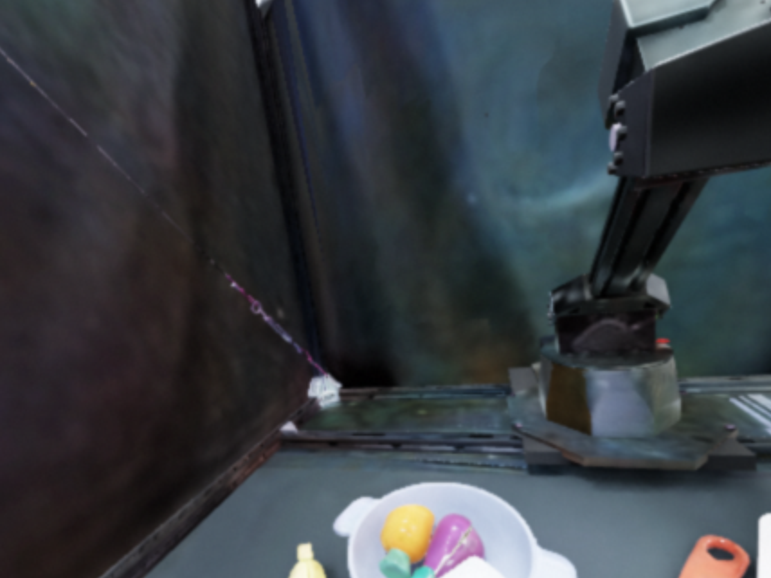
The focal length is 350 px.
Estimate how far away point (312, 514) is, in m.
0.361
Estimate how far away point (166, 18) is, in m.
0.419
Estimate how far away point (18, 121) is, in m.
0.275
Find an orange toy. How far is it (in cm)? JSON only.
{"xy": [408, 523], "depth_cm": 25.6}
